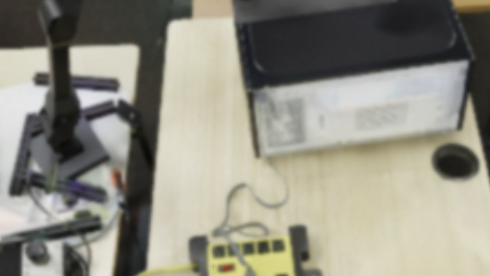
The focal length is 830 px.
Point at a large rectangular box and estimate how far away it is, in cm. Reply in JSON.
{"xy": [411, 57], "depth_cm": 157.5}
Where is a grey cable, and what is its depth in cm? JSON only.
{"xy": [222, 226], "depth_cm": 148.2}
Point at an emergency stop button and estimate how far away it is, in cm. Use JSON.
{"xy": [35, 256], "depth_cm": 152.3}
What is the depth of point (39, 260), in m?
1.525
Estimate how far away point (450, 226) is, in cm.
161.2
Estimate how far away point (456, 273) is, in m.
1.546
